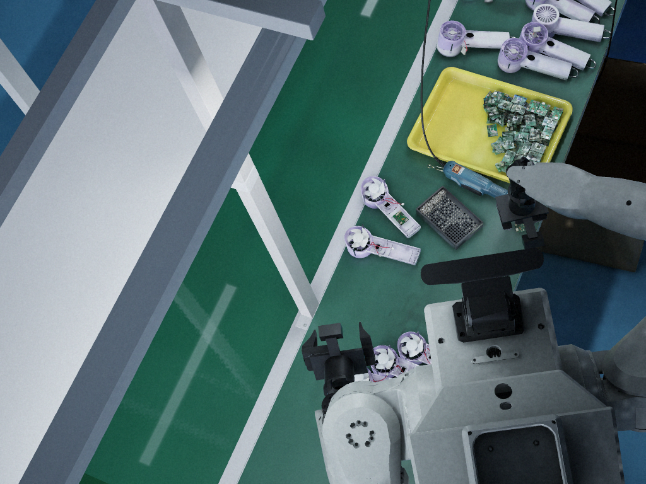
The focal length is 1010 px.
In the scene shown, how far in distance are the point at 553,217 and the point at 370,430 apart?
1453 millimetres

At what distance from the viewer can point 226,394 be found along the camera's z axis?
88.39 inches

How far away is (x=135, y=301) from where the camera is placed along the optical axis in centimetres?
110.0

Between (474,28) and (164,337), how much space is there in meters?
1.094

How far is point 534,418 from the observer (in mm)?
1288

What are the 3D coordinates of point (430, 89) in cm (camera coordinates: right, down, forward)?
(26.7, -37.8, 249.6)

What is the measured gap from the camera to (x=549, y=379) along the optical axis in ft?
4.475

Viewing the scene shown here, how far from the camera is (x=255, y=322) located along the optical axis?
2308mm

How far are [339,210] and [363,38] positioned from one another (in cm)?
50.1

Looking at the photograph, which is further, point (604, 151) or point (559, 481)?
point (604, 151)

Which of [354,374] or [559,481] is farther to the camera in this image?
[354,374]

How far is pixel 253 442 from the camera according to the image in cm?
218.3

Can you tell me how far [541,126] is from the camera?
238.9 centimetres

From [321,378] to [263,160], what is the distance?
730 mm

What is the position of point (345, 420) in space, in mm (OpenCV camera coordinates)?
(34, 271, 1527)

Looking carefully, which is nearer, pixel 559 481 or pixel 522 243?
pixel 559 481

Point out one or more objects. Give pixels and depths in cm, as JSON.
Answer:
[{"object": "fan", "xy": [564, 53], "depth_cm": 242.8}, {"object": "white rail", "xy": [400, 111], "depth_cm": 248.3}, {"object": "dark grey screw tray", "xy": [449, 213], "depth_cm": 232.9}, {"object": "blue electric screwdriver", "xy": [464, 178], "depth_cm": 233.7}]

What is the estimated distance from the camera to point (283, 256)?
1.995 m
